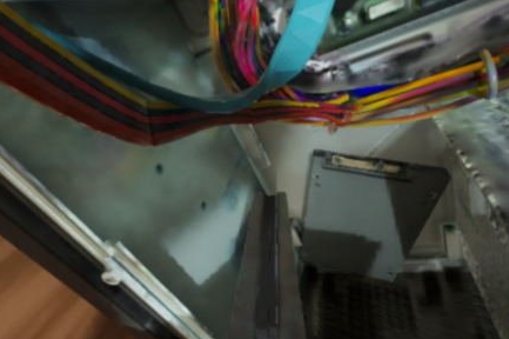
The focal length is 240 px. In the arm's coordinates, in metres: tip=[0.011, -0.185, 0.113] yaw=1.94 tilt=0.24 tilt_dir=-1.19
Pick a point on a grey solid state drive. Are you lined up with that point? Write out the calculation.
Grey solid state drive: at (380, 213)
Spot straight below the gripper: (290, 159)
Offset right in the image ≈ 0.058 m
Offset up in the image ≈ -0.025 m
Image right, in the arm's axes = (cos(yaw), sin(yaw)) = (cos(1.94), sin(1.94)) = (-0.361, 0.933)
Image up, in the arm's axes = (-sin(yaw), cos(yaw)) = (-0.933, -0.361)
Move = offset right × image right + offset up × image up = 0.058 × (-0.361, 0.933) + (-0.025) × (-0.933, -0.361) = (0.002, 0.063) m
Target = tip + move = (0.011, -0.185) + (0.002, 0.063) = (0.013, -0.122) m
Length of the move = √(0.002² + 0.063²) = 0.063 m
Lined up (within 0.02 m)? 0.063 ≥ 0.02, so no
